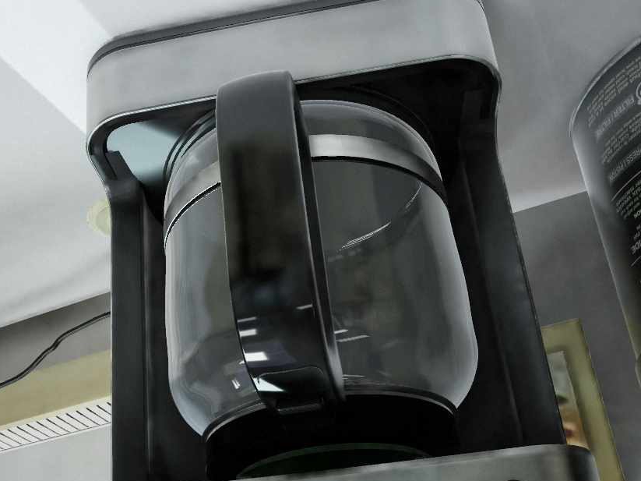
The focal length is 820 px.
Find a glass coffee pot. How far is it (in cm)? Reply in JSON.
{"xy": [342, 269], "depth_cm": 33.9}
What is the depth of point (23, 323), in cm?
99.6
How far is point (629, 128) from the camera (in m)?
0.43
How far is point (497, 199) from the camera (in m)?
0.40
